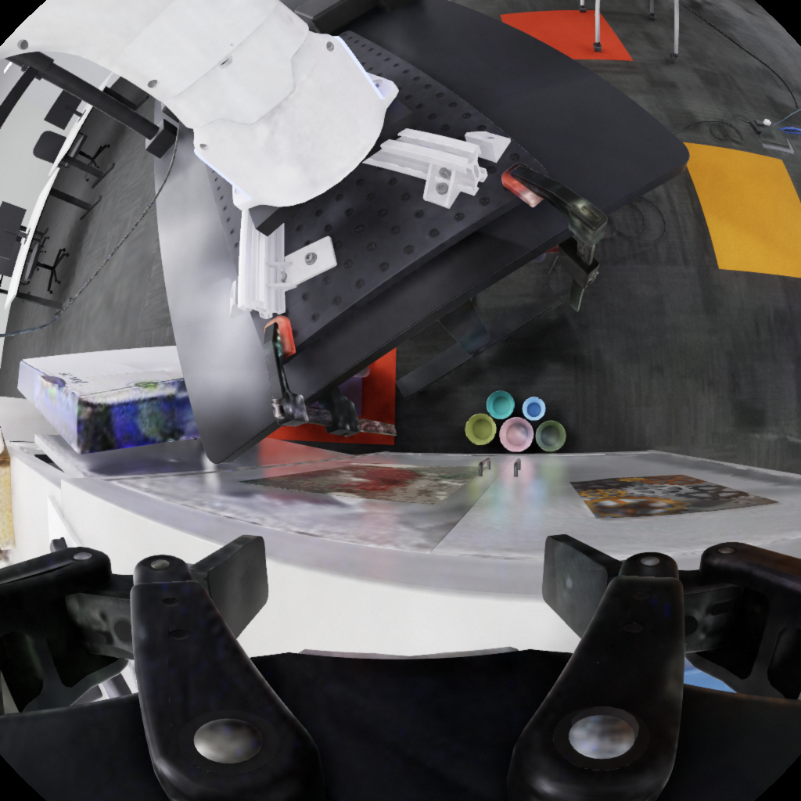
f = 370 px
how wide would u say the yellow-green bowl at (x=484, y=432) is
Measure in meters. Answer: approx. 0.097 m
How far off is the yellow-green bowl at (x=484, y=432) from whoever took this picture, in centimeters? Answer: approx. 117.5 cm
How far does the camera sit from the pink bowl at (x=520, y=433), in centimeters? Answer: approx. 113.2 cm
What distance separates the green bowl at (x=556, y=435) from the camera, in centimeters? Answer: approx. 108.9 cm
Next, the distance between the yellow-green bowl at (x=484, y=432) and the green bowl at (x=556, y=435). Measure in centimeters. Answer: approx. 23.5 cm
